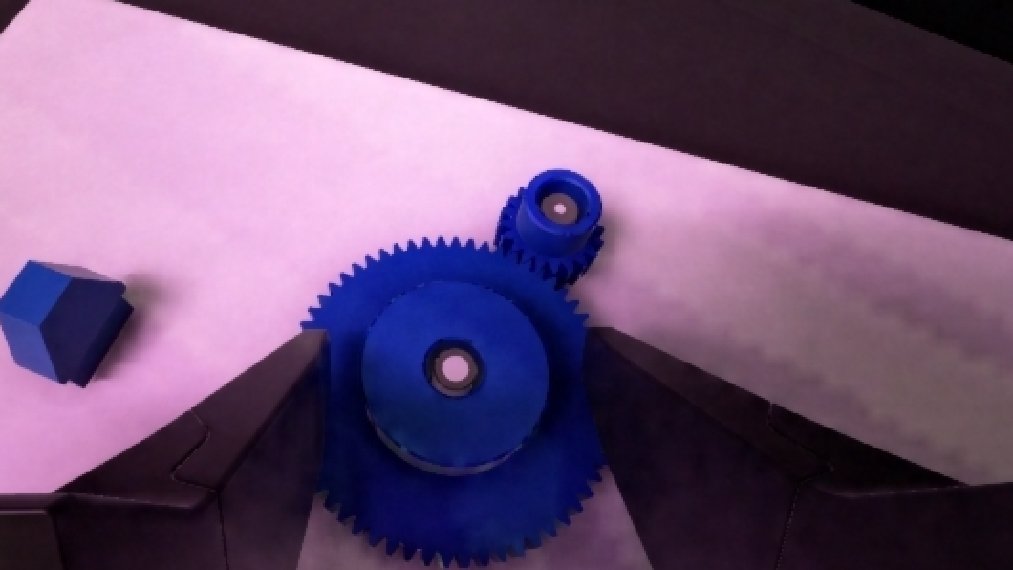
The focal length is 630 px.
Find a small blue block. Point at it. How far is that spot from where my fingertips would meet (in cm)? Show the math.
Where the fingertips would meet: at (456, 356), depth ~ 11.1 cm
Small blue block: at (71, 314), depth ~ 11.3 cm
Forward = object depth - fingertip depth = 11.3 - 11.1 = 0.2 cm
Right of the fingertips ~ -6.9 cm
Down from the fingertips ~ -0.7 cm
Distance = sqrt(forward**2 + right**2 + down**2) = sqrt(0.2**2 + (-6.9)**2 + (-0.7)**2) = 6.9 cm
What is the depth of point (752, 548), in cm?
6.6
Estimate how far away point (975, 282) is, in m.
0.143
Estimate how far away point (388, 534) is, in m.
0.107
